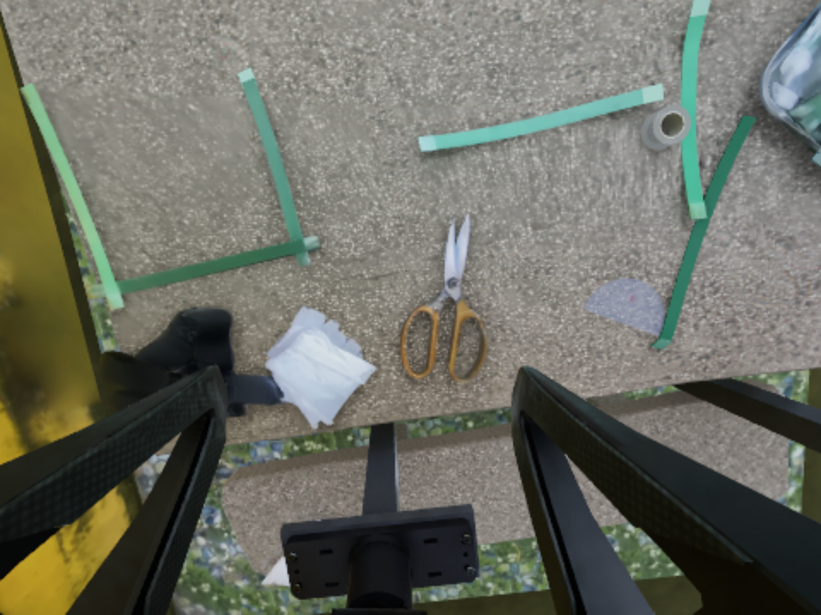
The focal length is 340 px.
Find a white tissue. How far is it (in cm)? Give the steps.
Pixel: (320, 369)
Edges: (279, 338), (350, 395)
Size in pixels = sqrt((350 - 279)**2 + (395 - 338)**2) = 91 px
Actual size ~ 11.4 cm
Depth = focal length * actual size / size in pixels = 340 * 11.4 / 91 = 42.6 cm
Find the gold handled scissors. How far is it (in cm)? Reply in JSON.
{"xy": [460, 308], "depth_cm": 40.3}
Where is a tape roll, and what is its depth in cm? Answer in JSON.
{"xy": [667, 113], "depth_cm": 36.4}
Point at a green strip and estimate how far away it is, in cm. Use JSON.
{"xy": [698, 226], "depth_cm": 39.7}
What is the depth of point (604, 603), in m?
0.07
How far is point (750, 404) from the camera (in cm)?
54.5
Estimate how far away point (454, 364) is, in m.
0.41
